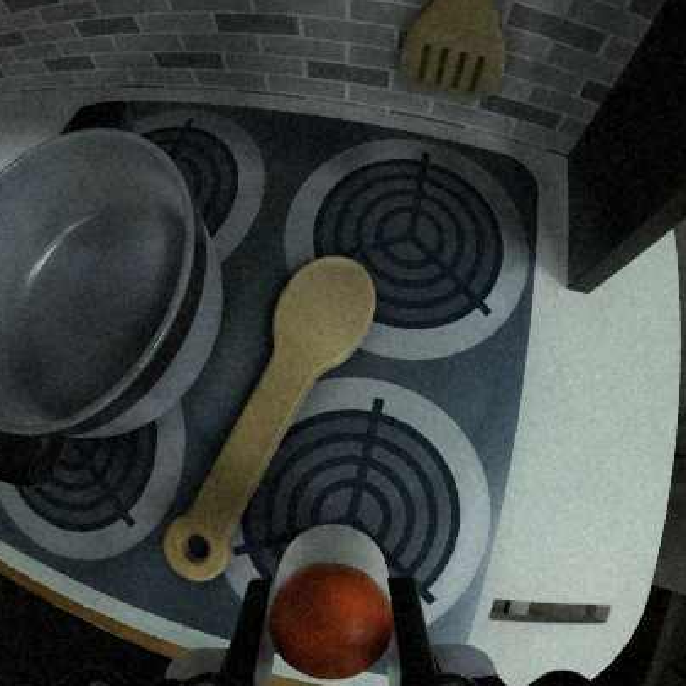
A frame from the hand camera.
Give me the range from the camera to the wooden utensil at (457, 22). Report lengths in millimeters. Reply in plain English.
The wooden utensil at (457, 22) appears at a camera distance of 152mm.
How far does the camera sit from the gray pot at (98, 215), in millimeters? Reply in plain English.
The gray pot at (98, 215) is at a depth of 207mm.
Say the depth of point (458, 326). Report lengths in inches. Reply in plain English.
In this image, the depth of point (458, 326) is roughly 7.8in.
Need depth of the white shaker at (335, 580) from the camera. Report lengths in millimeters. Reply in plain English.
In this image, the depth of the white shaker at (335, 580) is roughly 88mm.
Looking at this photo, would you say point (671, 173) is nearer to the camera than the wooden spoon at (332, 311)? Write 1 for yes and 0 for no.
1
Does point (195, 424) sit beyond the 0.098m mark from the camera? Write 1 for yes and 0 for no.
1
